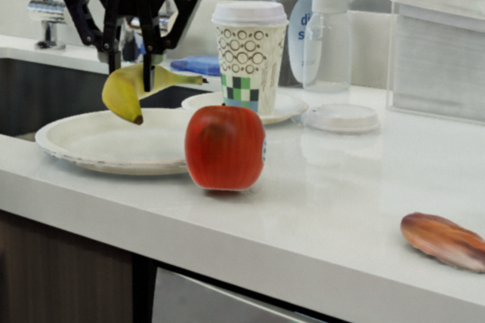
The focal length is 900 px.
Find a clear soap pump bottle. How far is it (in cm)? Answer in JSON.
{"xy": [332, 65], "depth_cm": 119.8}
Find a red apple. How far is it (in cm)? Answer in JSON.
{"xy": [237, 161], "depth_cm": 74.8}
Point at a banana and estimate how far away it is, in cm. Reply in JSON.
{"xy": [123, 95], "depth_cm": 81.9}
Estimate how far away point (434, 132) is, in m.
1.006
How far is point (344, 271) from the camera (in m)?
0.633
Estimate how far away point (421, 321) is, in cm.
60.2
